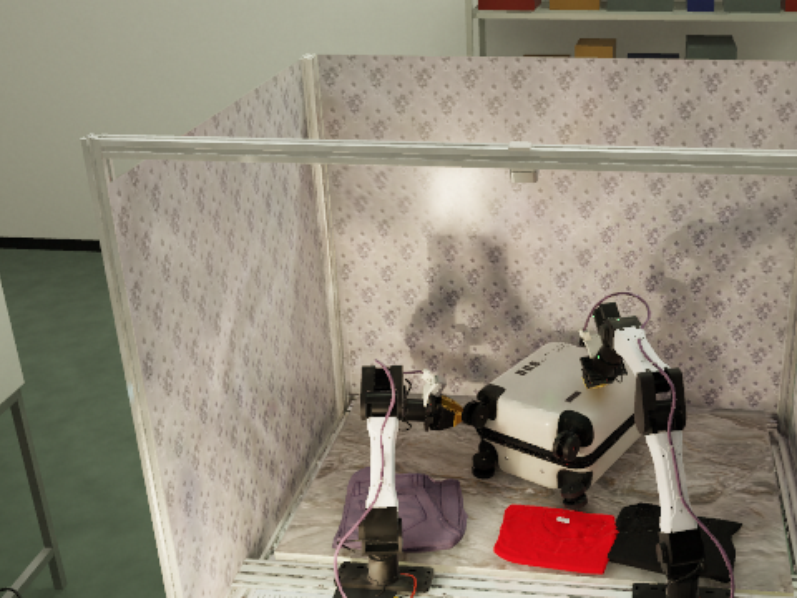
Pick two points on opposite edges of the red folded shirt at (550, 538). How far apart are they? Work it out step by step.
True size ≈ 24.8 cm
Edge pixels: (500, 532), (612, 546)
Apparent size = √((612 − 500)² + (546 − 532)²) = 113 px
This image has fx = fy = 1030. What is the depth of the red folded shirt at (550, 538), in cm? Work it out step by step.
Distance from the camera = focal length × true size / apparent size = 1030 × 24.8 / 113 = 226.1 cm
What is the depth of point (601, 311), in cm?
232.4
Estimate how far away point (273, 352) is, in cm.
232.4
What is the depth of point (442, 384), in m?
2.489
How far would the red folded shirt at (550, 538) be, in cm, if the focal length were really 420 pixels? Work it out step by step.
Distance from the camera = focal length × true size / apparent size = 420 × 24.8 / 113 = 92.2 cm
